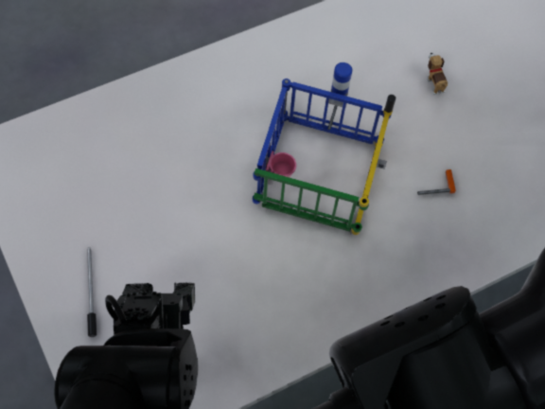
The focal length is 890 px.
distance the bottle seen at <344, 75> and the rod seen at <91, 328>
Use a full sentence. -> The 3D distance between the bottle seen at <344, 75> and the rod seen at <91, 328> comes to 0.54 m.
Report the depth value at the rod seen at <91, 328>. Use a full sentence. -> The depth of the rod seen at <91, 328> is 1.31 m.
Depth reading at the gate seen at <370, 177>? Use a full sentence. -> The depth of the gate seen at <370, 177> is 1.32 m.
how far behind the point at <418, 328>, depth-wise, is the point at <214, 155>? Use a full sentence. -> The point at <214, 155> sits deeper in the scene than the point at <418, 328>, by 0.85 m.
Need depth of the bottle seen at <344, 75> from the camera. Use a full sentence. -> The range from the camera to the bottle seen at <344, 75> is 1.36 m.
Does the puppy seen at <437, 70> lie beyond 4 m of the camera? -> no
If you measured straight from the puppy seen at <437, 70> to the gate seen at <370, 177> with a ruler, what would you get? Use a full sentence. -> Taking depth into account, the puppy seen at <437, 70> and the gate seen at <370, 177> are 0.30 m apart.
